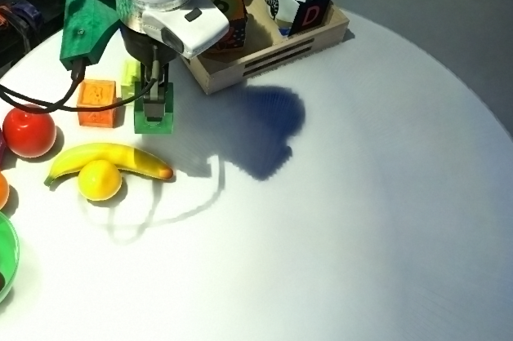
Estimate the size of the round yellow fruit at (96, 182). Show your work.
Actual size ≈ 5.9 cm
Edge pixels: (84, 195), (114, 165)
Apparent size = √((114 − 84)² + (195 − 165)²) = 42 px
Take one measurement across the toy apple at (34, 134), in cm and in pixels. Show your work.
Actual size ≈ 7.5 cm
Edge pixels: (2, 129), (55, 138)
Apparent size = √((55 − 2)² + (138 − 129)²) = 54 px
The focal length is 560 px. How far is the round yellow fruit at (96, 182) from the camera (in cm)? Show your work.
Depth = focal length × actual size / apparent size = 560 × 5.9 / 42 = 78.7 cm
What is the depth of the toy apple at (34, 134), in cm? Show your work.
Depth = focal length × actual size / apparent size = 560 × 7.5 / 54 = 77.8 cm
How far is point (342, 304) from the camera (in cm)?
75.4
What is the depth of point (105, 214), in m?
0.802
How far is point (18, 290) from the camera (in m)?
0.735
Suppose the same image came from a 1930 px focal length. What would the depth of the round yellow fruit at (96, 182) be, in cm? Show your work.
Depth = focal length × actual size / apparent size = 1930 × 5.9 / 42 = 271.1 cm
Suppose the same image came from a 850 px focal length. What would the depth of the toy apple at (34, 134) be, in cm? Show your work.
Depth = focal length × actual size / apparent size = 850 × 7.5 / 54 = 118.1 cm
